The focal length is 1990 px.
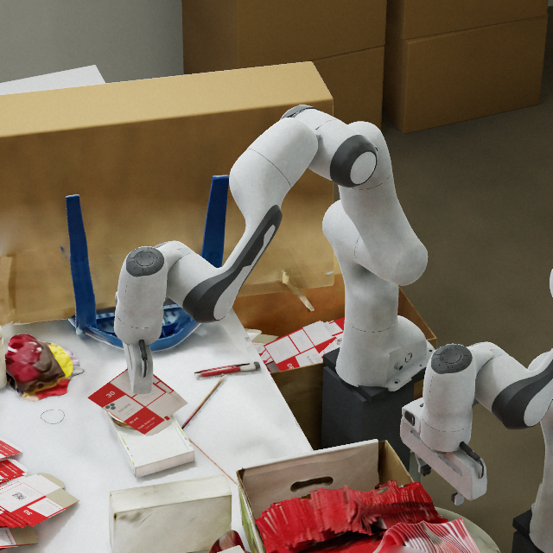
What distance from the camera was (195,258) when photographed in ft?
11.94

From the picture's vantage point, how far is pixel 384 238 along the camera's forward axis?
13.007 ft

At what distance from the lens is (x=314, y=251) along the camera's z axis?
439.4cm

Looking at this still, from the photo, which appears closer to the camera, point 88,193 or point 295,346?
point 88,193

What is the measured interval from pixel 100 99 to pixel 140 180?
0.632 feet

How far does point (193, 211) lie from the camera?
14.032ft

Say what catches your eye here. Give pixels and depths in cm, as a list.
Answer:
- blue plastic basket (83, 325): 433.5 cm
- small white box (141, 447): 403.7 cm

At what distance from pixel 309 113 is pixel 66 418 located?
0.86 m

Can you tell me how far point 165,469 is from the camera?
4.03 metres

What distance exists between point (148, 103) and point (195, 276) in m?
0.72

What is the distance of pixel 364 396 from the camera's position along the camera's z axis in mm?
4207

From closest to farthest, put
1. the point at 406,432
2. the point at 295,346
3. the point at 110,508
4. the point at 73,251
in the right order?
the point at 406,432
the point at 110,508
the point at 73,251
the point at 295,346

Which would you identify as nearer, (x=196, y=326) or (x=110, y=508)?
(x=110, y=508)

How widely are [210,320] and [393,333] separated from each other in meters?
0.66

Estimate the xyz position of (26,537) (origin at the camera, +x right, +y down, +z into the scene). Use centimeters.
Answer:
(-48.3, 50.4, 384.3)

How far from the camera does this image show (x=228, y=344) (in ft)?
14.27

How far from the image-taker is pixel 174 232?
14.077 ft

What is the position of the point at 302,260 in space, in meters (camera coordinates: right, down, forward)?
(0.058, -0.035, 4.398)
